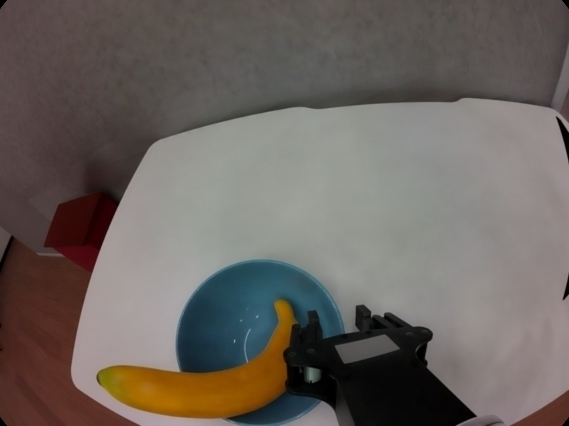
[INFO] the point at (315, 226)/the yellow banana @ (144, 391) closer to camera: the yellow banana @ (144, 391)
[INFO] distance between the point at (514, 100) and the yellow banana @ (144, 391): 34 inches
[INFO] relative depth the point at (441, 37) wrt the point at (354, 383): 9 inches
[INFO] depth of the point at (183, 74): 17 inches
[INFO] the point at (253, 43) observed depth: 15 inches
[INFO] excess range of the point at (514, 100) relative to the point at (342, 249): 4 inches
[INFO] point-to-point distance the point at (441, 37)–the point at (253, 43): 15 inches
